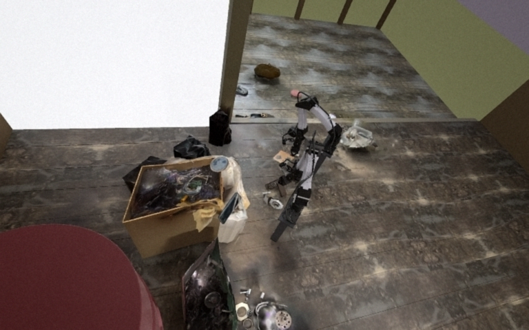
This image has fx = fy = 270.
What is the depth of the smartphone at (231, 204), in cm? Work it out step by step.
Real span: about 18.1 cm
Edges: (220, 221), (239, 194)
Span in the image = sqrt((239 - 220)^2 + (221 - 194)^2) = 33 px
Distance = focal length * real span / span in the image = 270 * 18.1 / 33 = 148.1 cm
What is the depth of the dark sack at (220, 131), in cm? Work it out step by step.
Real span: about 33.2 cm
Edges: (220, 105), (220, 146)
Span in the image = 146 - 105 = 41 px
Distance = focal length * real span / span in the image = 270 * 33.2 / 41 = 218.6 cm
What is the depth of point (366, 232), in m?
2.062
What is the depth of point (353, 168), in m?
2.432
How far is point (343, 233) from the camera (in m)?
2.012
